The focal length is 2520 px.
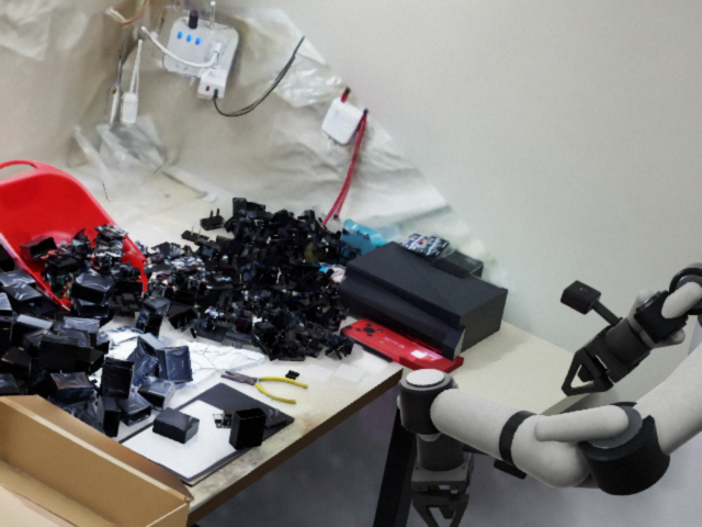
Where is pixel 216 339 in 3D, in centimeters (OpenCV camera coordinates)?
(-20.1, 11.4, 376.8)

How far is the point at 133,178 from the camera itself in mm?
4215

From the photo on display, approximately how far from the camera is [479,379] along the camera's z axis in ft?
12.494

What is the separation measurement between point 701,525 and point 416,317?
56.8 centimetres

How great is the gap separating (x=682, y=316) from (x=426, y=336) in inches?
24.01

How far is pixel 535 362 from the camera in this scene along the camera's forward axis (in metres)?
3.885

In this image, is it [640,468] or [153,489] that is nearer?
[640,468]

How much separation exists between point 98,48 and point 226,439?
0.913 meters

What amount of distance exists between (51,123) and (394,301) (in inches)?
26.66

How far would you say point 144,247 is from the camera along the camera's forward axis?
3.951 metres

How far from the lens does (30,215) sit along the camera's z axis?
12.886 ft

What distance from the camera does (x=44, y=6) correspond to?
399.5cm

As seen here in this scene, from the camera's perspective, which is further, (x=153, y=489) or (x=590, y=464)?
(x=153, y=489)

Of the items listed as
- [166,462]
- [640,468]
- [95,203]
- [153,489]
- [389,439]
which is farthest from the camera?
[389,439]

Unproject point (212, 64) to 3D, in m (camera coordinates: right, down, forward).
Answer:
(-0.224, -0.322, 4.068)

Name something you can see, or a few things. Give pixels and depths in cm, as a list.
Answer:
- black rectangular box [171,426]: 348.4 cm

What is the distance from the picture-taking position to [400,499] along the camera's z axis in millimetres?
4147

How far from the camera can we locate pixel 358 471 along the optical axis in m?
4.341
